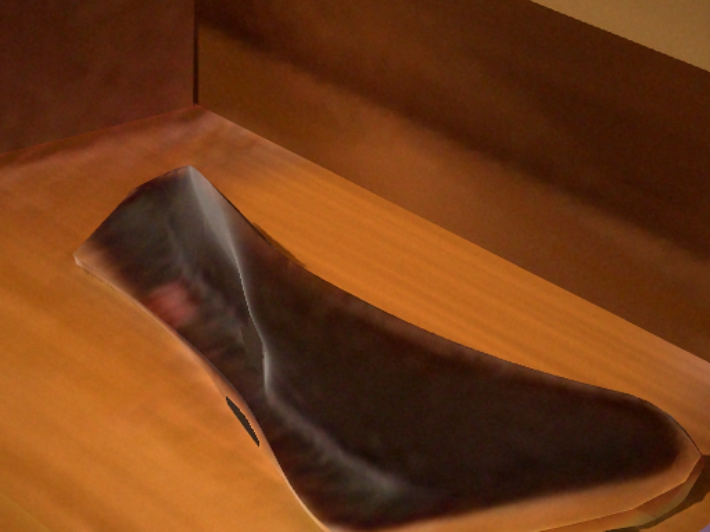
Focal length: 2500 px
Given 0.2 m, is the spot at (423, 335) nearer the camera than that?
1. Yes 2. No

2

what is distance of the spot at (298, 419) to the camera
1. 0.50 m 2. 0.88 m

1

Estimate how far the spot at (423, 335) lies from the spot at (329, 499) in the physical scene.
1. 0.02 m 2. 0.04 m 3. 0.01 m

2

From where this photo was taken, how far away is the spot at (168, 220)?
1. 0.59 m 2. 0.11 m 3. 0.20 m 4. 0.34 m

1

Range to the spot at (316, 438)?
1. 0.71 m 2. 0.49 m 3. 0.35 m

2

How far does the camera sit from the spot at (187, 219)?
1. 0.17 m 2. 0.58 m 3. 0.09 m 4. 0.31 m

2

does the camera sit more than 0.37 m from the spot at (572, 419)
1. No 2. Yes

2

